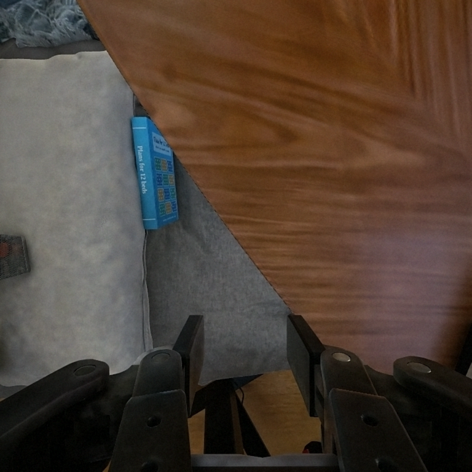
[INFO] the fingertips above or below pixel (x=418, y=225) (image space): below
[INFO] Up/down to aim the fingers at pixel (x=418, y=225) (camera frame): up
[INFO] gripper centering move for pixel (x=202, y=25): 0.030 m left; 0.210 m up
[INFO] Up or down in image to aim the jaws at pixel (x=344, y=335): down
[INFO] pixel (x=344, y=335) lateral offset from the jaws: 0.085 m right
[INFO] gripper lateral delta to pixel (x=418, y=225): 0.156 m right
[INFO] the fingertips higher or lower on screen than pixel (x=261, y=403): higher
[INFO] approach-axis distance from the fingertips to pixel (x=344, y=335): 0.081 m
